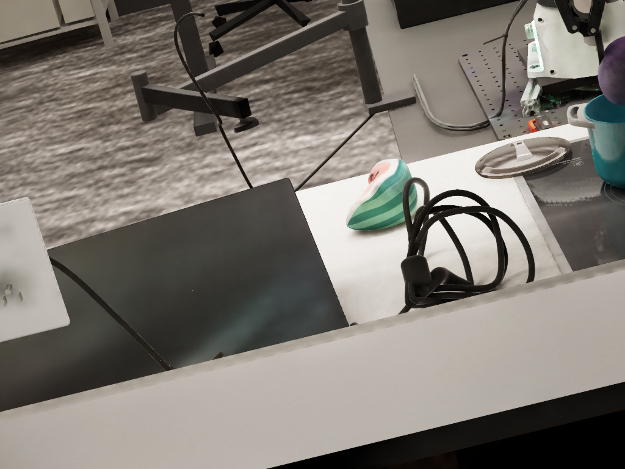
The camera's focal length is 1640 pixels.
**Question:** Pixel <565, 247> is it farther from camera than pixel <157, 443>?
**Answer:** yes

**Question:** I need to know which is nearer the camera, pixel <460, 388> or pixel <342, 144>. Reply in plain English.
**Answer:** Pixel <460, 388>, by the look of it.

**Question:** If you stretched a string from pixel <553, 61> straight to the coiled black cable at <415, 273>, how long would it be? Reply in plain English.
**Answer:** The distance is about 92 cm.

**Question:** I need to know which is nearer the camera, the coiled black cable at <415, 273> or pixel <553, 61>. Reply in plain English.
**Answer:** The coiled black cable at <415, 273> is closer.

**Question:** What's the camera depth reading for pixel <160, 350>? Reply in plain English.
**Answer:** About 156 cm from the camera.

